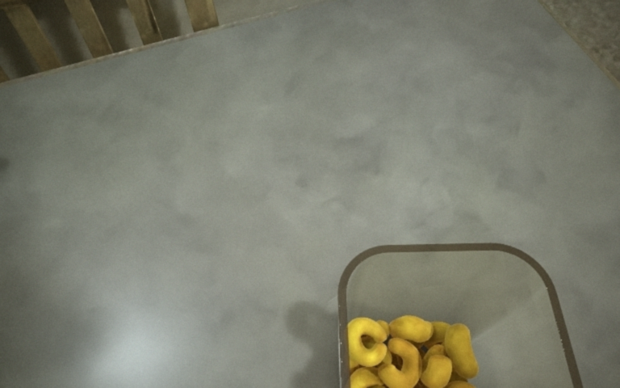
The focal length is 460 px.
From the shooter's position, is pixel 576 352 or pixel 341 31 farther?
pixel 341 31

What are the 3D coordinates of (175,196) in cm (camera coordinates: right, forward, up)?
(-12.3, 42.1, -0.3)

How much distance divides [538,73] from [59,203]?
1.614ft

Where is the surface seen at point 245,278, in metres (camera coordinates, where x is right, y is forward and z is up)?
(-0.054, 0.381, -0.070)

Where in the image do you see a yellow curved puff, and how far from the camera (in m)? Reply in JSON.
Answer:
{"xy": [359, 352], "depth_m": 0.294}

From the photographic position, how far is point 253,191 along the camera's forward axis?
42.1cm

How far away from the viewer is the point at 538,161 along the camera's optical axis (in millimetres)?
429

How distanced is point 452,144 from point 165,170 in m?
0.275

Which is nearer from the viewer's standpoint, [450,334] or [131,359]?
[450,334]

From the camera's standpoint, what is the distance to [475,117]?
45.6cm

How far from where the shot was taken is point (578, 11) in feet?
5.291

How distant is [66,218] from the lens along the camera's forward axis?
0.413 metres

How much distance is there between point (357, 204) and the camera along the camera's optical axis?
41.2 cm

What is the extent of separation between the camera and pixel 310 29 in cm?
52.3

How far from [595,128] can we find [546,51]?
0.350 feet

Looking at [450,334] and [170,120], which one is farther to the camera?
[170,120]

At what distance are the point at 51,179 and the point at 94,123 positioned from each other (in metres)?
0.070

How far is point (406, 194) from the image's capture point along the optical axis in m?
0.416
